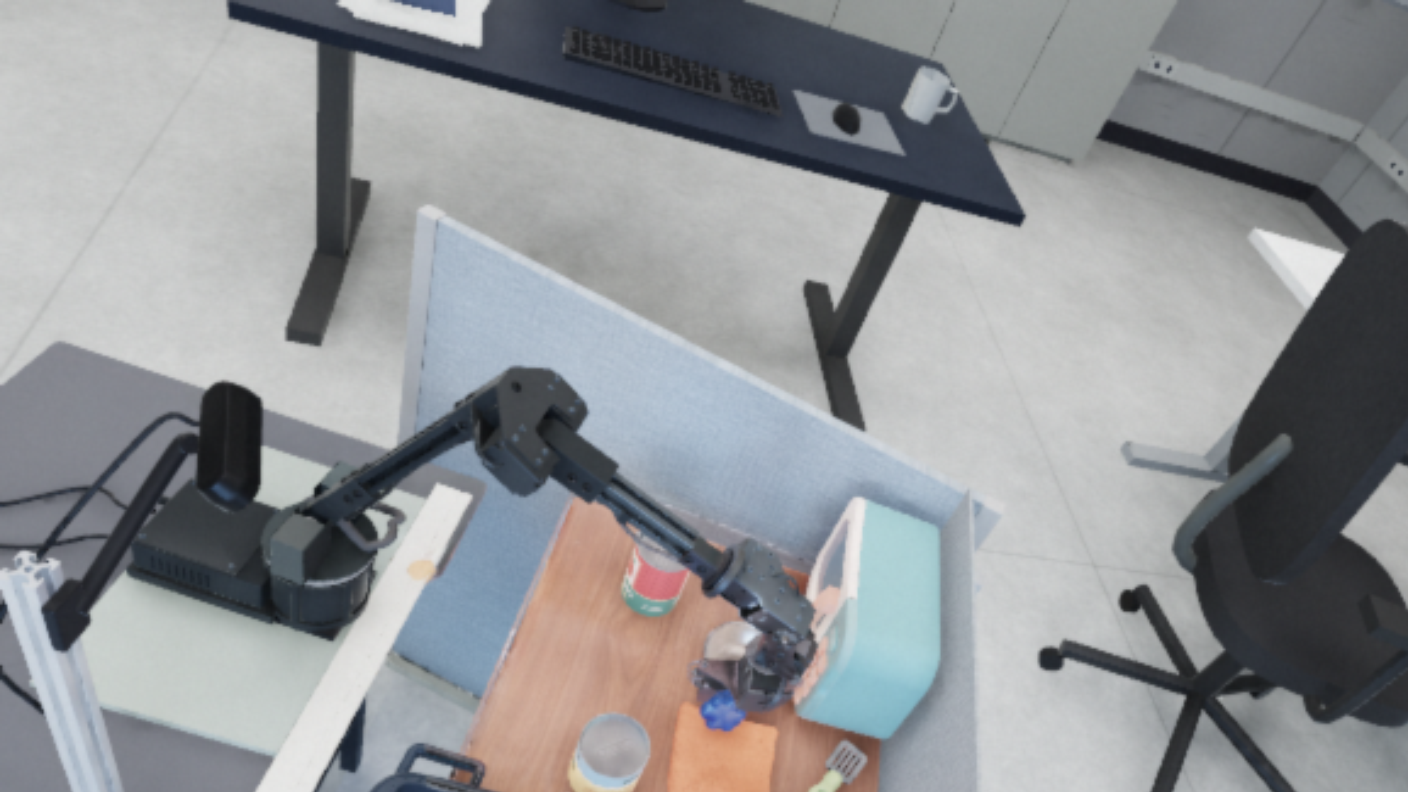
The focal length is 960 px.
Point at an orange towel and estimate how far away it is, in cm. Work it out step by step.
Location: (702, 771)
Edge pixels: (672, 750), (769, 773)
Apparent size = √((769 − 672)² + (773 − 750)²) = 100 px
Physical size ≈ 10.0 cm
Distance = focal length × physical size ÷ apparent size = 960 × 10.0 ÷ 100 = 96.0 cm
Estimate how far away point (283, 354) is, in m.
2.052
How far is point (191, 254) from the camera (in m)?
2.166
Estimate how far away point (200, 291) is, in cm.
209.9
